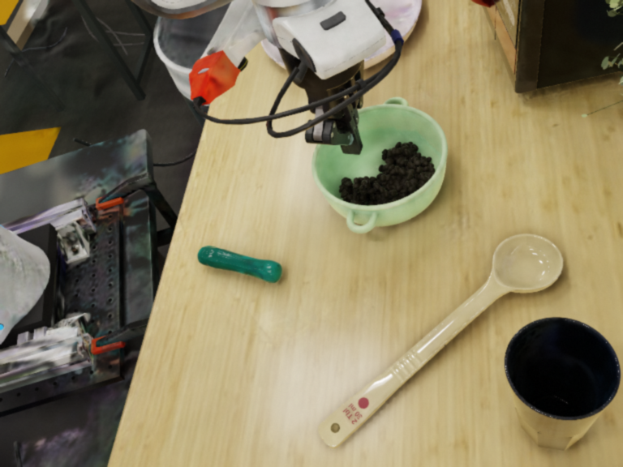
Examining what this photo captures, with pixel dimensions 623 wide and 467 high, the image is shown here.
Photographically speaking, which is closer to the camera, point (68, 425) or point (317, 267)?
point (317, 267)

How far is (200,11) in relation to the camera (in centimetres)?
49.0

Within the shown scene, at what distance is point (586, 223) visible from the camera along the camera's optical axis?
0.640 metres

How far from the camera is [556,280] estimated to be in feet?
1.950

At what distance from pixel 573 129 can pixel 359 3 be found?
0.345m

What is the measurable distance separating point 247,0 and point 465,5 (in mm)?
419

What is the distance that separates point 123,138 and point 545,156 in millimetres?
681

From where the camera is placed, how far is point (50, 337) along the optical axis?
76.9 cm

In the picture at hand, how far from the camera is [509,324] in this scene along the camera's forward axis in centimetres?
60.1

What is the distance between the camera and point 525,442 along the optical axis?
0.538 metres

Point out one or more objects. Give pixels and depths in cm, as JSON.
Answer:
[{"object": "cup", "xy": [544, 352], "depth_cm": 49.3}, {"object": "teal green rod", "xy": [255, 267], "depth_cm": 69.2}, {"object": "beige spoon", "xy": [515, 263], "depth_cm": 63.2}]

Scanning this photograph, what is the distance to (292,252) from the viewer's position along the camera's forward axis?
71.8 cm

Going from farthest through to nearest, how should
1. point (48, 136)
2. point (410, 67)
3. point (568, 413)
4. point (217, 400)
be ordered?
point (48, 136), point (410, 67), point (217, 400), point (568, 413)

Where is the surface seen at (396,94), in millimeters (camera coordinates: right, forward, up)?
(113, 817, 186)

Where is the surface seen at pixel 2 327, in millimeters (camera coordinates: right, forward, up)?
(-386, 767, -118)

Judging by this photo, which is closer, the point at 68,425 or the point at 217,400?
the point at 217,400

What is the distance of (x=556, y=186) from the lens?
0.675 m

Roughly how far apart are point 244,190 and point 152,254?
7.47 inches
